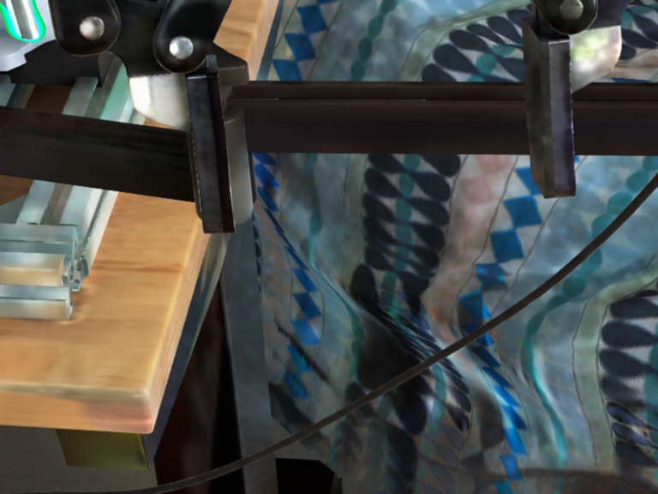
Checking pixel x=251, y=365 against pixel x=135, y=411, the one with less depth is pixel x=135, y=411.
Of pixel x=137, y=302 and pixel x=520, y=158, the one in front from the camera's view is pixel x=137, y=302.
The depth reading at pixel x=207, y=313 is one thousand three hundred fifty-six millimetres.
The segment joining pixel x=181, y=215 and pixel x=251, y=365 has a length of three hundred nine millimetres.
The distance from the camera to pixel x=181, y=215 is one thousand one hundred seventy-seven millimetres.
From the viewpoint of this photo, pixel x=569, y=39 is four hundred thirty-five millimetres away.
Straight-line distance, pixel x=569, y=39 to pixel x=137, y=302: seven hundred six millimetres.
